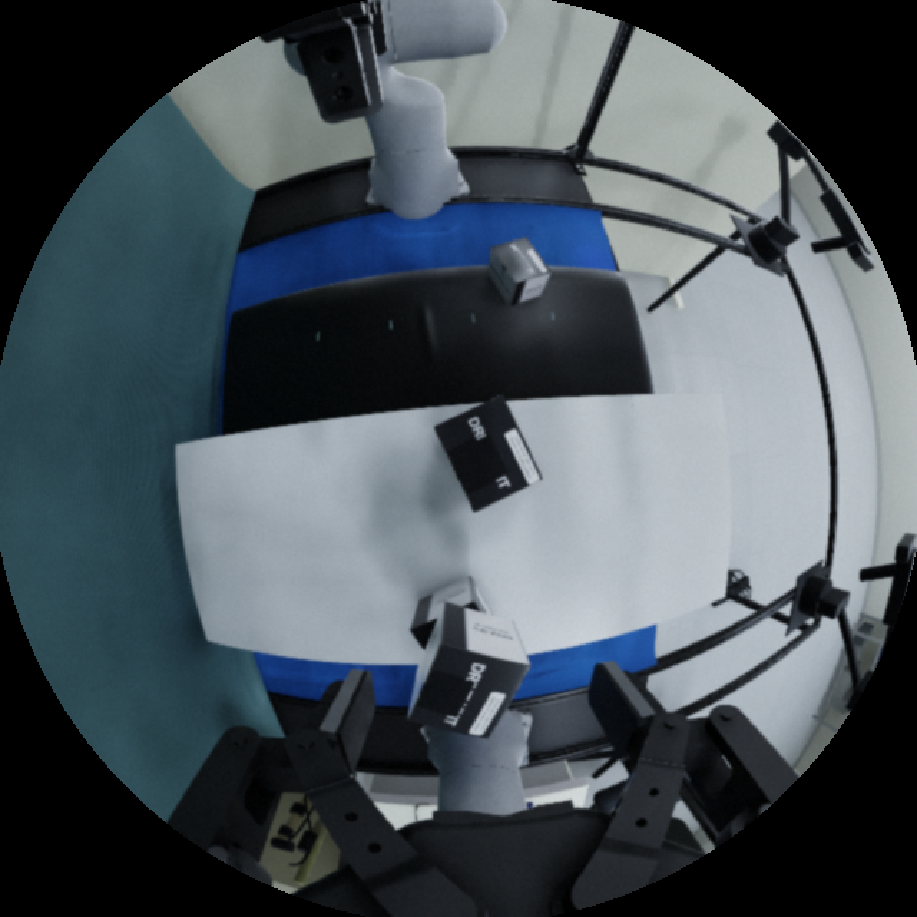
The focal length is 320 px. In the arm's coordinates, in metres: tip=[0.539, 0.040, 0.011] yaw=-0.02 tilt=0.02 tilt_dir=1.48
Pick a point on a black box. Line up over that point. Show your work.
Black box: at (502, 460)
Going straight down, the gripper lands at: (474, 604)
Offset right in the image ≈ 0.016 m
Offset up in the image ≈ 0.090 m
Image right, in the arm's axes = (cos(yaw), sin(yaw)) = (cos(-0.02), sin(-0.02)) = (1.000, -0.020)
Image up, in the arm's axes = (-sin(yaw), cos(yaw)) = (0.020, 1.000)
Move = offset right * image right + offset up * image up = 0.016 * (1.000, -0.020) + 0.090 * (0.020, 1.000) = (0.018, 0.090) m
New position = tip + move = (0.539, 0.040) + (0.018, 0.090) = (0.557, 0.130) m
Distance to move = sqrt(0.018^2 + 0.090^2) = 0.092 m
Already lined up (within 0.02 m)? 0.092 >= 0.02, so no
